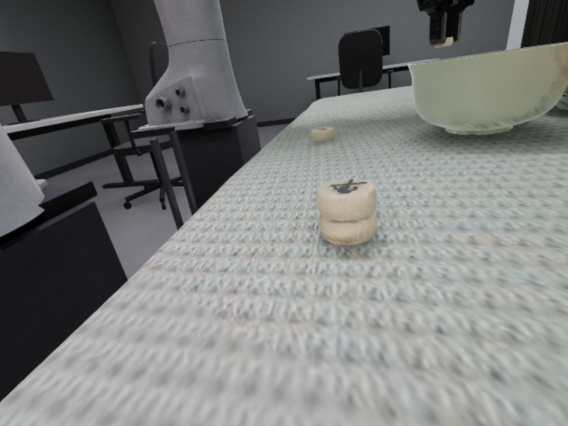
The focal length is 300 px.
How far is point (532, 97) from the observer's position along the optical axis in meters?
0.211

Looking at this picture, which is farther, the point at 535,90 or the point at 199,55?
the point at 199,55

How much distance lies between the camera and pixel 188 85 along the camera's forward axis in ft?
1.792

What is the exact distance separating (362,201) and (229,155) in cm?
50.1

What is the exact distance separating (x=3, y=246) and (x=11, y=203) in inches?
1.02

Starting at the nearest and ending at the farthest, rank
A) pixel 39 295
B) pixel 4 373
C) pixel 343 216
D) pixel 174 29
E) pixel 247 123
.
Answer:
pixel 343 216 < pixel 4 373 < pixel 39 295 < pixel 174 29 < pixel 247 123

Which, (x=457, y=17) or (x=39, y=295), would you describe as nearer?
(x=39, y=295)

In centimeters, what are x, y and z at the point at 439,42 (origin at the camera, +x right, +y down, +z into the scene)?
(22.8, -25.0, 44.1)

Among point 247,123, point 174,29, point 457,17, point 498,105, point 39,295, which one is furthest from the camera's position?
point 247,123

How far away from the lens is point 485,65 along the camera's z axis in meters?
0.207

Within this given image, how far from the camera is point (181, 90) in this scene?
0.547 meters

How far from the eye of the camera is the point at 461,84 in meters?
0.221

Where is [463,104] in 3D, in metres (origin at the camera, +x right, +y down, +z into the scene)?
(0.135, -0.082, 0.226)

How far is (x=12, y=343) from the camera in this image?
177mm

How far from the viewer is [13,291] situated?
0.179 meters

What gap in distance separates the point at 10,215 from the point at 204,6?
48.8cm

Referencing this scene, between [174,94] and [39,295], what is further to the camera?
[174,94]

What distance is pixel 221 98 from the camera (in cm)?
56.8

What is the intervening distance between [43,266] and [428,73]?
1.016ft

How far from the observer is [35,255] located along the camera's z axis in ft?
0.631

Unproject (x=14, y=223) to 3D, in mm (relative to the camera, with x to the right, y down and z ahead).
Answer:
(-163, 6, 183)

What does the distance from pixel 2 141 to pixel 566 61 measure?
0.389m

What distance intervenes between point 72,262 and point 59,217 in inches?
1.30
